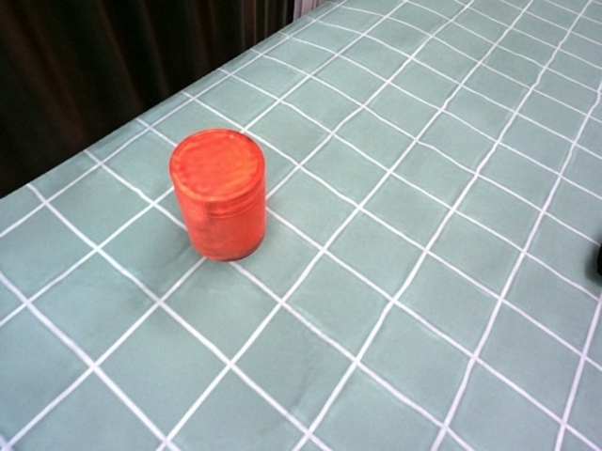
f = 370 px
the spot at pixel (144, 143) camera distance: 0.229 m
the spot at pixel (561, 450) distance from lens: 0.162 m
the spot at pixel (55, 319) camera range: 0.170 m
